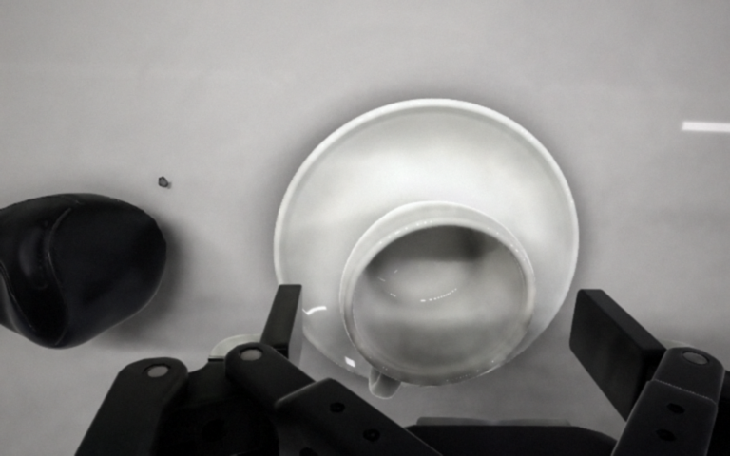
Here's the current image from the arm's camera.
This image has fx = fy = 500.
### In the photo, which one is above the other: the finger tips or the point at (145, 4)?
The point at (145, 4) appears above the finger tips in the photo.

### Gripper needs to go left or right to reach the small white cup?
For the small white cup, it's right.

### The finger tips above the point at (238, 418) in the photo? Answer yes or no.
Yes.

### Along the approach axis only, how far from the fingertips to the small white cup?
About 3.6 cm along the axis.

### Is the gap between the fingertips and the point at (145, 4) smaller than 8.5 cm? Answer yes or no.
No.

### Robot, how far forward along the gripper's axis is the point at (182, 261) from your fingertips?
Approximately 4.8 cm.

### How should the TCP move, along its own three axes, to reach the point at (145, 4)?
You'd move 10.2 cm left, 9.6 cm up and 4.8 cm forward.

